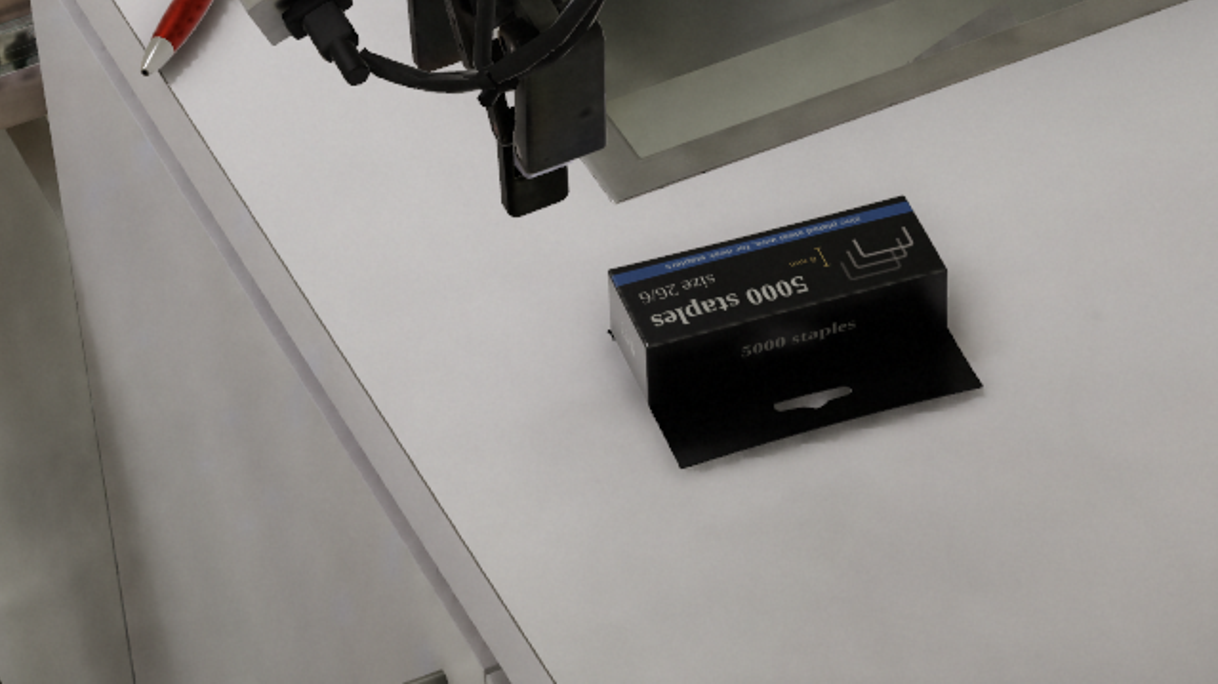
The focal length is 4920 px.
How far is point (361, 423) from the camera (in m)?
1.718
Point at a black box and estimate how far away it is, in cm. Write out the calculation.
Pixel: (681, 334)
Opposite edges: (631, 373), (947, 287)
Apparent size = sqrt((947 - 631)**2 + (373 - 287)**2) = 327 px
Real size ~ 11.3 cm
Depth = focal length * real size / apparent size = 4920 * 11.3 / 327 = 170.0 cm
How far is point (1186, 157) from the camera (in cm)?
176.0
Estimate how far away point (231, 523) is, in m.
1.961
